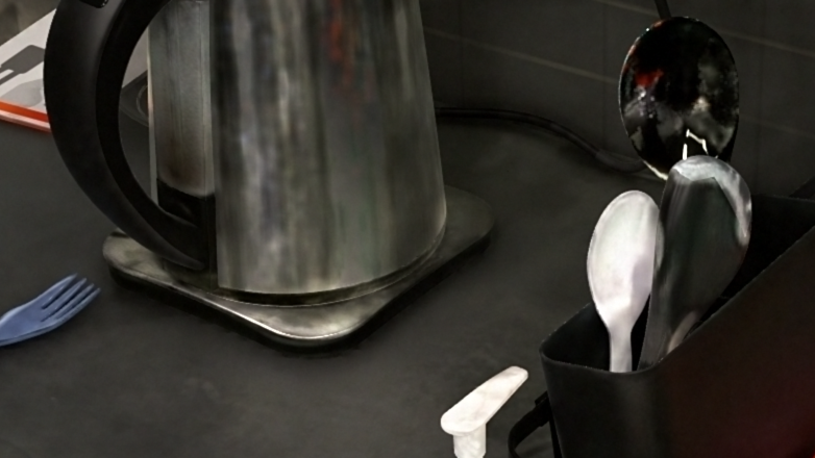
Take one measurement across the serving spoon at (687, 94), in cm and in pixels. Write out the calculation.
Actual span ~ 5.0 cm
Endpoints: (620, 113), (737, 80)
Span in pixels = sqrt((737 - 620)**2 + (113 - 80)**2) = 122 px
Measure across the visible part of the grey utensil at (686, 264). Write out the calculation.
Actual span ~ 3.5 cm
Endpoints: (653, 260), (736, 271)
Span in pixels = sqrt((736 - 653)**2 + (271 - 260)**2) = 84 px
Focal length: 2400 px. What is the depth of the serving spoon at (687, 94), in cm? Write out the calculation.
Distance from the camera = focal length * actual span / span in pixels = 2400 * 5.0 / 122 = 98.4 cm
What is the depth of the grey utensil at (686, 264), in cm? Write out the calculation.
Distance from the camera = focal length * actual span / span in pixels = 2400 * 3.5 / 84 = 100.0 cm
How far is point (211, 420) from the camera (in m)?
1.17
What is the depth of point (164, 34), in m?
1.16
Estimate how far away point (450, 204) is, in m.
1.29
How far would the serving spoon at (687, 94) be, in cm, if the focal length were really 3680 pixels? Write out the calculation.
Distance from the camera = focal length * actual span / span in pixels = 3680 * 5.0 / 122 = 150.8 cm
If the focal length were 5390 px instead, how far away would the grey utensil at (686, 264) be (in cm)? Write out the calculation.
Distance from the camera = focal length * actual span / span in pixels = 5390 * 3.5 / 84 = 224.6 cm
